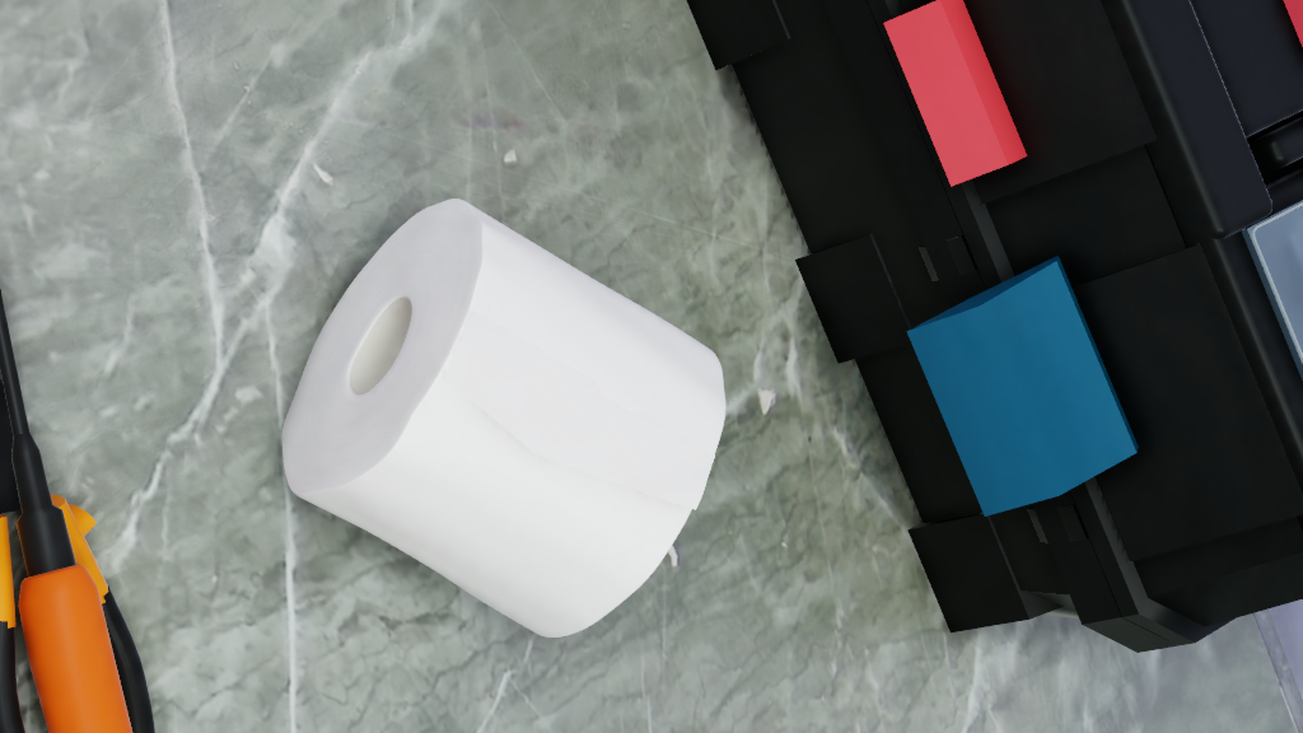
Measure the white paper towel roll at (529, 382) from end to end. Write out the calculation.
True size ≈ 10.7 cm
Opposite edges: (422, 563), (592, 278)
Size in the image = sqrt((592 - 422)^2 + (563 - 278)^2) = 332 px
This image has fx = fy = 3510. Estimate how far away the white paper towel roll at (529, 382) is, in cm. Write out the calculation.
Distance from the camera = focal length * true size / size in the image = 3510 * 10.7 / 332 = 113.1 cm
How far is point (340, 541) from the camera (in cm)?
117.7
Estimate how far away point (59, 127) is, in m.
1.146
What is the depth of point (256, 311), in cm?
117.5
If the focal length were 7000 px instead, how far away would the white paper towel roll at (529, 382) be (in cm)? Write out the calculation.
Distance from the camera = focal length * true size / size in the image = 7000 * 10.7 / 332 = 225.6 cm
